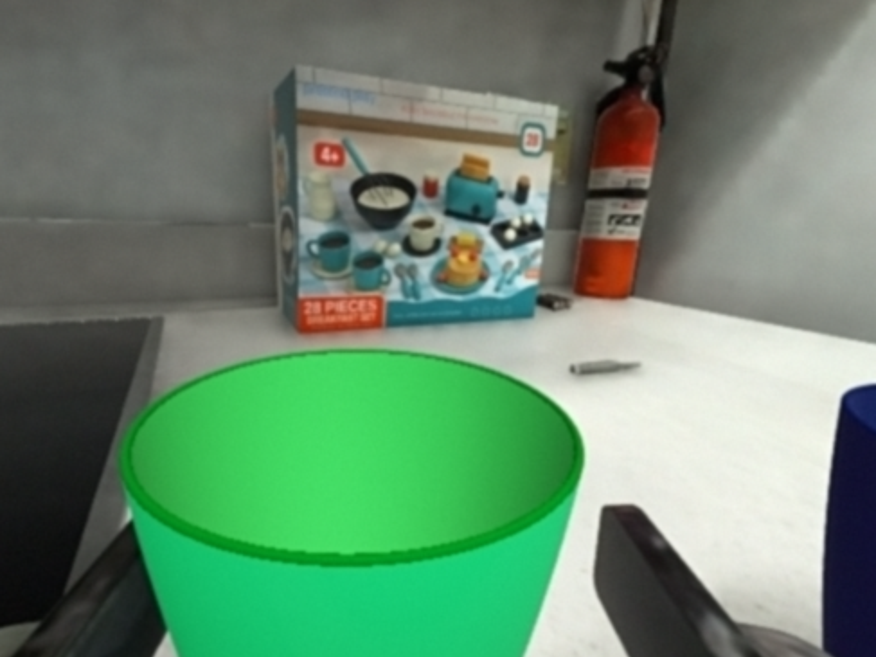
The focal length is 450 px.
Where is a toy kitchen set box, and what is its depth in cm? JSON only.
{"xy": [414, 251], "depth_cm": 46.6}
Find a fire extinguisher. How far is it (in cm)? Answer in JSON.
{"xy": [601, 258], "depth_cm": 69.1}
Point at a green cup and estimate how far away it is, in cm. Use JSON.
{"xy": [326, 584], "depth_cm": 4.8}
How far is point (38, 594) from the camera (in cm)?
13.0
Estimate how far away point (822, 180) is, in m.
0.561
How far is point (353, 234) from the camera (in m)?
0.437
